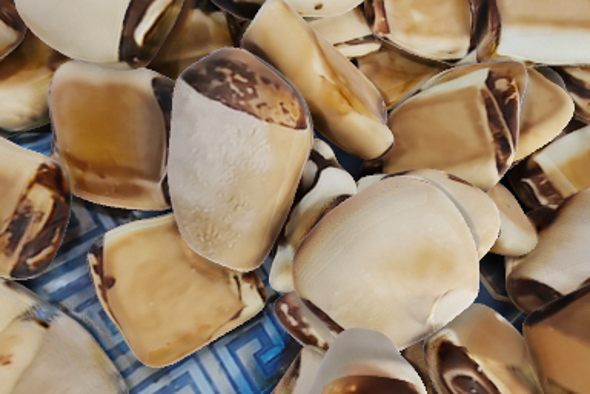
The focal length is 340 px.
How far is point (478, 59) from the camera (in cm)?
31.0
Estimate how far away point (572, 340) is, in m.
0.23
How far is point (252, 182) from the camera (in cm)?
21.2
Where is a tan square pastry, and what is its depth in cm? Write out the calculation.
Pixel: (177, 280)
Opposite edges: (138, 220), (210, 342)
Apparent size = sqrt((210 - 138)**2 + (342 - 220)**2) = 142 px
True size ~ 11.2 cm
Depth = focal length * true size / apparent size = 340 * 11.2 / 142 = 26.8 cm
